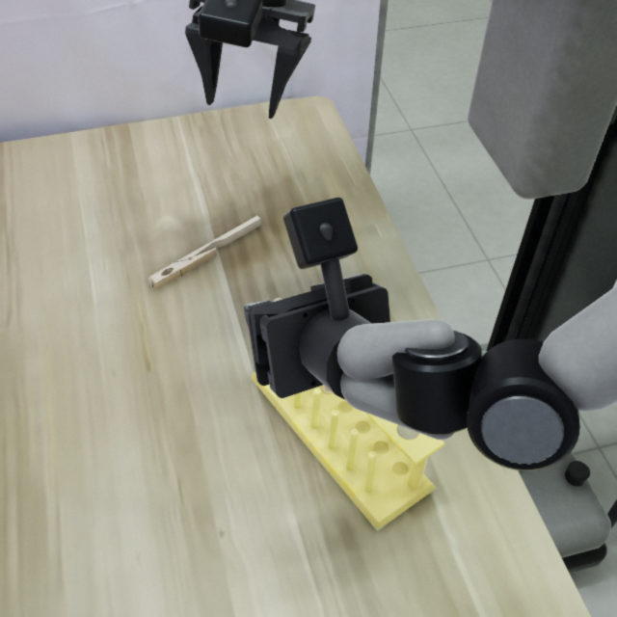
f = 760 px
Q1. Where along the depth axis is the wooden test tube holder at 175,271, counting from the camera?
a: 150.2 cm
b: 98.3 cm
c: 42.1 cm
d: 64.3 cm
A1. b

Q2. For this image, is the spot at 453,272 less than 160 cm away from the camera?
a: No
b: Yes
A2. a

Q3. please estimate depth for the spot at 228,261
a: 386.3 cm
b: 101.5 cm
c: 198.0 cm
A3. b

Q4. From this vantage point, how far off is the spot at 228,592?
a: 111.0 cm
b: 72.9 cm
A4. b

Q5. Can you tell how far the spot at 216,336 is from the camera?
a: 93.2 cm
b: 47.5 cm
A5. a

Q6. What's the distance from my viewpoint to the spot at 290,112?
a: 77.6 cm
b: 123.8 cm
A6. b

